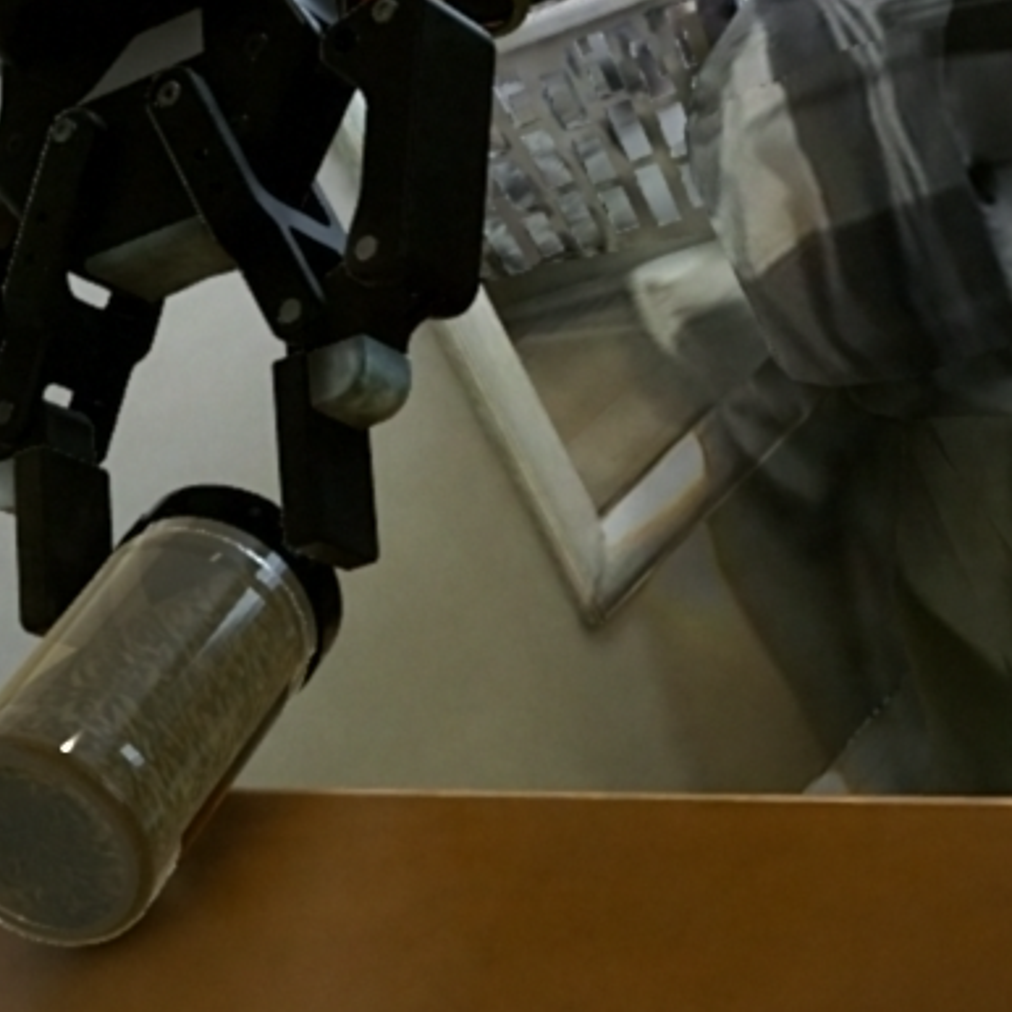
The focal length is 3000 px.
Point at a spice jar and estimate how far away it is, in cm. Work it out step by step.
Location: (135, 782)
Endpoints: (25, 660), (222, 797)
Apparent span = √((222 - 25)² + (797 - 660)²) = 240 px
True span ≈ 4.2 cm
Depth = focal length × true span / apparent span = 3000 × 4.2 / 240 = 52.5 cm
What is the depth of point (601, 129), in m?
2.434
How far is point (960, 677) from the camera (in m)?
2.127
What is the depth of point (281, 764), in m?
1.845
